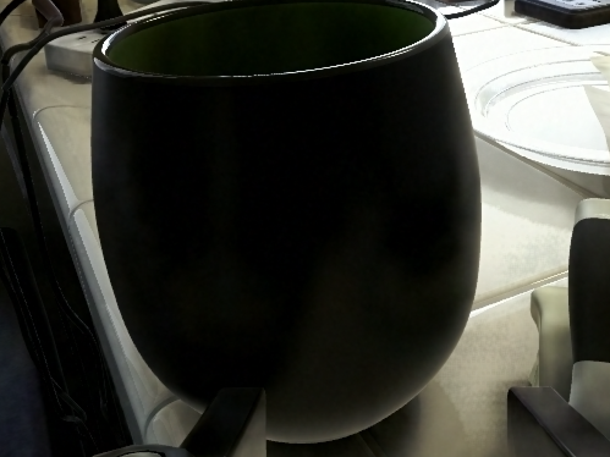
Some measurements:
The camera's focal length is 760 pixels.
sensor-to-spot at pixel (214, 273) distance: 167 millimetres.
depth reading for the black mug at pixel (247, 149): 156 millimetres.
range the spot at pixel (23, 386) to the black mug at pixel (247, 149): 703 millimetres.
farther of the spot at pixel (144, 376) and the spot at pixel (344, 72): The spot at pixel (144, 376).
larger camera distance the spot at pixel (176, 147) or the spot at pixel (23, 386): The spot at pixel (23, 386).
